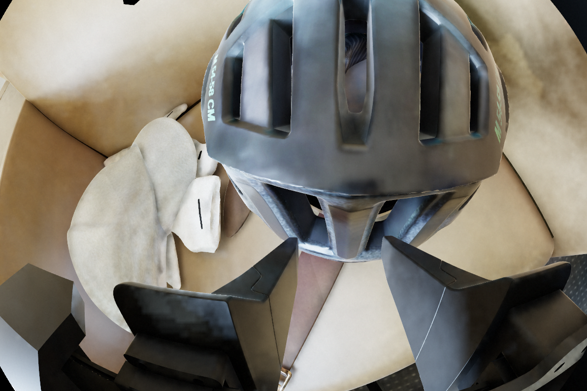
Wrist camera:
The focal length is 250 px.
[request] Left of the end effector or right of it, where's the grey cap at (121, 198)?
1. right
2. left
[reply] 2
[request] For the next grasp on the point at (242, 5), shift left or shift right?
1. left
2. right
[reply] 1
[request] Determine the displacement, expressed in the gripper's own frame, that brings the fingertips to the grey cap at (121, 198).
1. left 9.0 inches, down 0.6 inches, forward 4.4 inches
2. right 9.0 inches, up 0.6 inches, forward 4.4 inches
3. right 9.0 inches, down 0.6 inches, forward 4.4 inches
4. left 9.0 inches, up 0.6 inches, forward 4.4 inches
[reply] 1
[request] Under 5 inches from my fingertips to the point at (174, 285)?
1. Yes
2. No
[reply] 2
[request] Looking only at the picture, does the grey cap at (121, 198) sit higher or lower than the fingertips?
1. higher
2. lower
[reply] 1
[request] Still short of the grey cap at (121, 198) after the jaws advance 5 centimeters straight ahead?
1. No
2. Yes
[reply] 2
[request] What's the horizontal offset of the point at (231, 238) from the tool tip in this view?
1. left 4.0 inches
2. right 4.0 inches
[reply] 1
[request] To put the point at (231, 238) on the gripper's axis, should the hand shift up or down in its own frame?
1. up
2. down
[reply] 2
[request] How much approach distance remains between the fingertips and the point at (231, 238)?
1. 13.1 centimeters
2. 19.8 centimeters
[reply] 1
